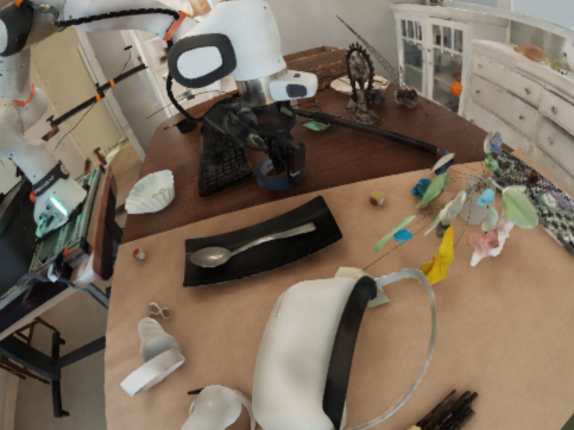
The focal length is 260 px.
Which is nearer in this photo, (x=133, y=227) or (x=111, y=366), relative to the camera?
(x=111, y=366)

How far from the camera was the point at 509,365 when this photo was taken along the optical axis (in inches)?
7.73

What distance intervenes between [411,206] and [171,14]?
55.2 cm

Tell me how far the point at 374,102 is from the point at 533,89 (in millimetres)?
1240

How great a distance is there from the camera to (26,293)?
384mm

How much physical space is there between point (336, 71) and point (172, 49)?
3.017 ft

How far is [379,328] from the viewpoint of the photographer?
0.291 metres

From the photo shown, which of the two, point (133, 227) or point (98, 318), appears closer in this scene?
point (133, 227)

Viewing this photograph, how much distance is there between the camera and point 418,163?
502 millimetres

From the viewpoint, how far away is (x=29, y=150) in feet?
1.339

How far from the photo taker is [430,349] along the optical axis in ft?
0.566

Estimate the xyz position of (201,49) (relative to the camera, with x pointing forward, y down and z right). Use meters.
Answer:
(0.289, -0.230, -0.117)

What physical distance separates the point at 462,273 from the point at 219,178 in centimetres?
52.5

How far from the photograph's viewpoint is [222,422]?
18.0cm

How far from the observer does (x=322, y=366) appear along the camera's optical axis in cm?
20.7

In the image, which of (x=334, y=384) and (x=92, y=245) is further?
(x=92, y=245)

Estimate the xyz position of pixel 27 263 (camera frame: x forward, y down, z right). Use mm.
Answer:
(470, 145, -772)
